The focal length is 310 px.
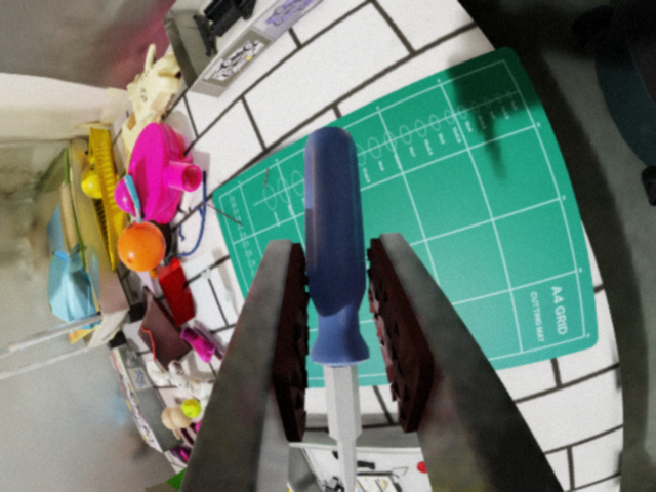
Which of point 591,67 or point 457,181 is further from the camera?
point 591,67

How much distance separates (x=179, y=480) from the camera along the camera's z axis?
36.6 centimetres

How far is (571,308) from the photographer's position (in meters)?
0.168

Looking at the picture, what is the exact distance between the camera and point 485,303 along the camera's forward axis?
0.654 ft

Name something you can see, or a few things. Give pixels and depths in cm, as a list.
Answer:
- toy kit box (145,399): 47.5 cm
- pink rounded container (163,172): 29.5 cm
- white toy horse (176,369): 35.8 cm
- blue handled screwdriver (337,163): 7.5 cm

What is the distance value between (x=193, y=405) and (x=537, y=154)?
1.643ft

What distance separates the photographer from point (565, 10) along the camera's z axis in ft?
1.638

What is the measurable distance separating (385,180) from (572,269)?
148 millimetres

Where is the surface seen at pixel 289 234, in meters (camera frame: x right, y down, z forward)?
(-0.033, -0.010, 0.271)

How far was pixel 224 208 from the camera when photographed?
1.005ft

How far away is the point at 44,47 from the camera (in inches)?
7.93

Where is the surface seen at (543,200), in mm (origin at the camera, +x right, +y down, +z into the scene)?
(141, -30, 170)

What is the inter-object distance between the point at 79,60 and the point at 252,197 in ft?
0.984

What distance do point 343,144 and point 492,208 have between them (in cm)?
15.3

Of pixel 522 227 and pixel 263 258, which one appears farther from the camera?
pixel 522 227

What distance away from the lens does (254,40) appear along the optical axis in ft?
0.777

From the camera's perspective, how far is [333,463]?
29.7cm

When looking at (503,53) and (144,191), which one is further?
(144,191)
